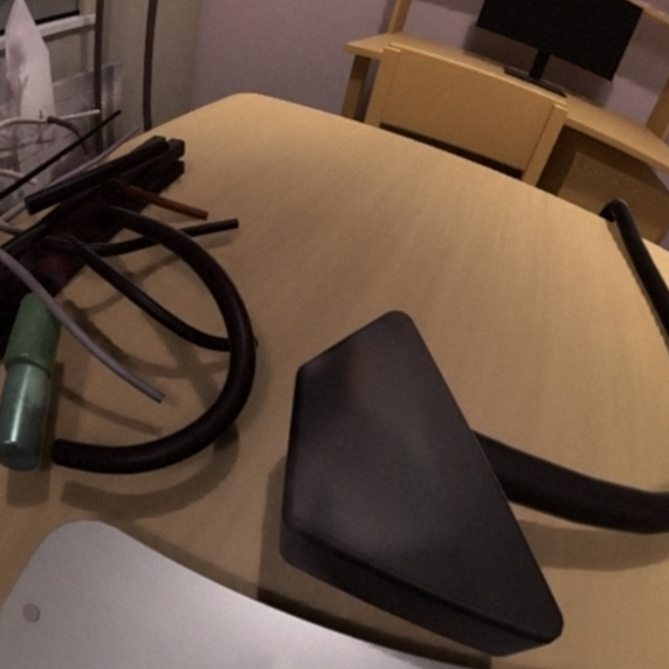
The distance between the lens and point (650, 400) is 0.21 metres.
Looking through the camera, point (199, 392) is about 0.18 metres away.
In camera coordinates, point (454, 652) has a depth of 0.12 metres.
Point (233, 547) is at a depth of 0.14 metres.
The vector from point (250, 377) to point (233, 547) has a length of 0.06 metres.
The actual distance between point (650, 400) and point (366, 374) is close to 0.19 metres.
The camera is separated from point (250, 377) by 0.14 metres.
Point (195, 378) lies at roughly 0.18 metres from the camera.
